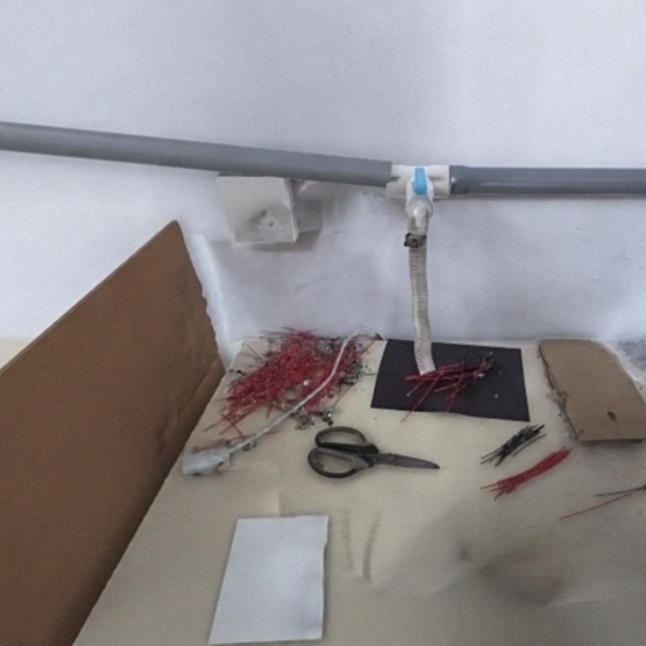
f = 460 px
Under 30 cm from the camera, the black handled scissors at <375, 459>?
no

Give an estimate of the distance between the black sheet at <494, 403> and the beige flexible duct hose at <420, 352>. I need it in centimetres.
15.9 cm

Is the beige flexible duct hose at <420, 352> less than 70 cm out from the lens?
yes

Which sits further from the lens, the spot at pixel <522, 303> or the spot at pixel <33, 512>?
the spot at pixel <522, 303>

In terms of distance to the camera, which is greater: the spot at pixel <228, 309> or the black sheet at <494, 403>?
the spot at pixel <228, 309>

